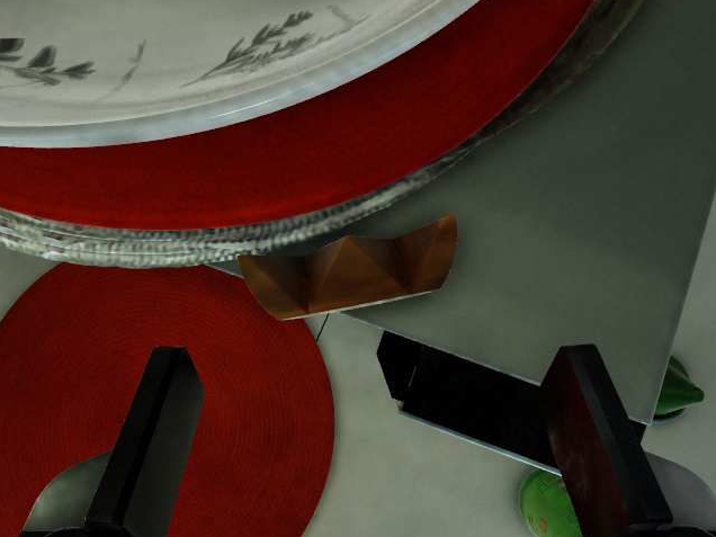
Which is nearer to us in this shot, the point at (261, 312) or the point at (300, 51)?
the point at (300, 51)

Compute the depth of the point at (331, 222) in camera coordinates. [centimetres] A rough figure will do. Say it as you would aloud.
eighteen centimetres

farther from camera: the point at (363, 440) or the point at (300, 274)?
the point at (363, 440)

